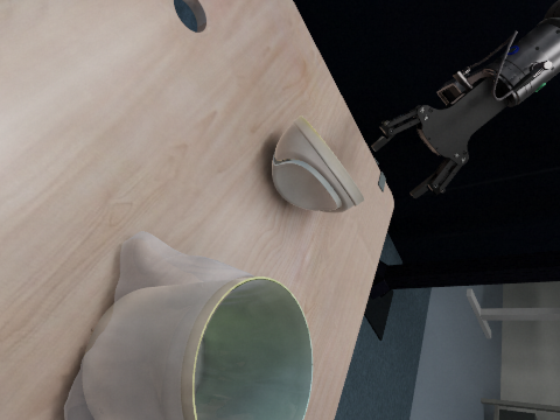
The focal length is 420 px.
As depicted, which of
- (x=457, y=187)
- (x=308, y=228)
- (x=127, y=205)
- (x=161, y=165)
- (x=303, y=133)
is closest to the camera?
(x=127, y=205)

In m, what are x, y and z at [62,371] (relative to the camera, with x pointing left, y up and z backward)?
(0.165, -0.122, -0.308)

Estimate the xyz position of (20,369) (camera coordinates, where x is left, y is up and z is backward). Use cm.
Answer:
(18.4, -11.3, -28.6)

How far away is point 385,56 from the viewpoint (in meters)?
1.632

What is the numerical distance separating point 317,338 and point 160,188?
1.030 ft

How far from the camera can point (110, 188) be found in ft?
1.197

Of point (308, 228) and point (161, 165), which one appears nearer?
point (161, 165)

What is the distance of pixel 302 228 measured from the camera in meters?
0.596

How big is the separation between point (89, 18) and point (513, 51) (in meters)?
0.451

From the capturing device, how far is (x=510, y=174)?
175.8 cm

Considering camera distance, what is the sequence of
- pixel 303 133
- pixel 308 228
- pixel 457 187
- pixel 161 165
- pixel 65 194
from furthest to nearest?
pixel 457 187, pixel 308 228, pixel 303 133, pixel 161 165, pixel 65 194

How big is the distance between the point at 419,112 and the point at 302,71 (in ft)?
0.771

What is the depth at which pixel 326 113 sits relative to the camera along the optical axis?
2.326 ft

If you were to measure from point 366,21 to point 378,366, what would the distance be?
4.860 ft

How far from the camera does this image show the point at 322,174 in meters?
0.479

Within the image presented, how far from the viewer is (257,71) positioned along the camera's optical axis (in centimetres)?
57.2

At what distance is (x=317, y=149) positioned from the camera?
0.474 meters

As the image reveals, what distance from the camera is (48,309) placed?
30.7 cm

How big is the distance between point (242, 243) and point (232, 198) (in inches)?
2.11

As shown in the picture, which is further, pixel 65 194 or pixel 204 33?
pixel 204 33

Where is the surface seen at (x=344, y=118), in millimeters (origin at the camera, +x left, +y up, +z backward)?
(-117, 167, -762)

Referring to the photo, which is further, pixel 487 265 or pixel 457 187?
pixel 457 187

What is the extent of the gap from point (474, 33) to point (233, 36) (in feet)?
4.078
